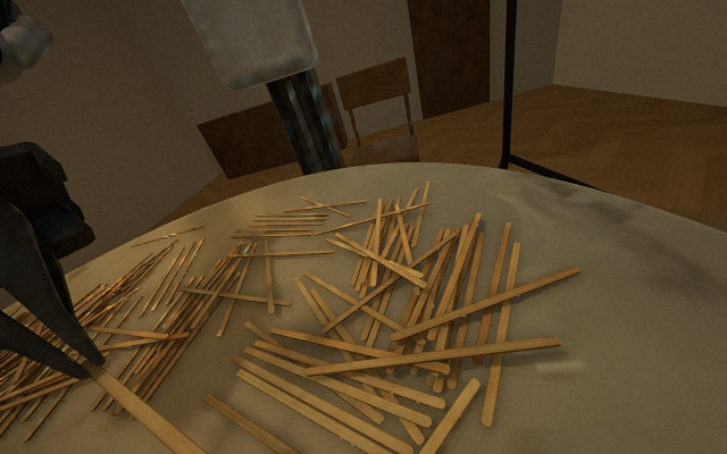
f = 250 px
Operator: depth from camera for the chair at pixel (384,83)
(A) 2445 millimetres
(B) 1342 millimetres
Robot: B
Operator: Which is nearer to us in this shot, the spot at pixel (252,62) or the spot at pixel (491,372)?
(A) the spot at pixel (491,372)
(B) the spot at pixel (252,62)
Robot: A
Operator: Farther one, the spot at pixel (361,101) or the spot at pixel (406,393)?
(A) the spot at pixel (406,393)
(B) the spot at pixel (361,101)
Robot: B
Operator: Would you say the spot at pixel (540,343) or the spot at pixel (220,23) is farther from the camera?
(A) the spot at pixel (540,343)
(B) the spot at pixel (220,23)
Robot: B
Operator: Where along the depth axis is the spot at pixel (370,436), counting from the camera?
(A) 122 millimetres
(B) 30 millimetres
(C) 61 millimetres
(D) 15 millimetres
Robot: A
